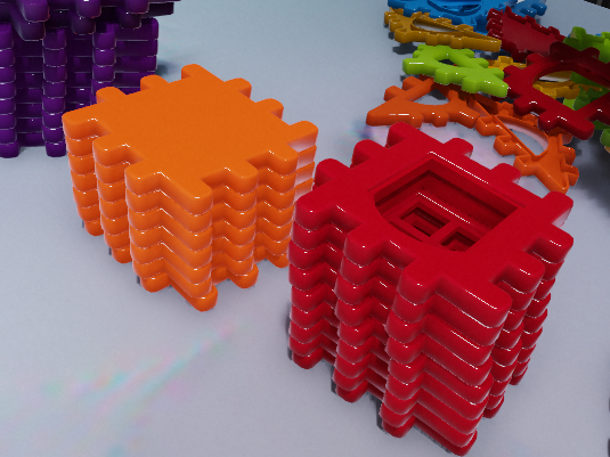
Query: Is the point at (x=358, y=162) further away from the camera than the red tile @ (x=352, y=298)? Return a boolean.
Result: true
Query: Next: the point at (x=219, y=244) or the point at (x=395, y=319), which is closer to the camera?
Result: point at (x=395, y=319)
Query: please estimate depth for the point at (x=374, y=276)
Measure in cm. Round it. Digits only.
Result: 14
Query: How much distance separates the camera from the point at (x=271, y=226), in cm? Round it. Digits only.
Result: 19
Query: Depth reading at the point at (x=237, y=202), in cm? Round it. Digits only.
Result: 17
Query: Please tell me the depth of the point at (x=399, y=119) as seen from the camera. Measure in cm. Round it. Digits only.
Result: 27
Query: How far is the point at (x=399, y=119) away from the point at (x=374, y=276), in cm? Round it. Digits only.
Result: 14
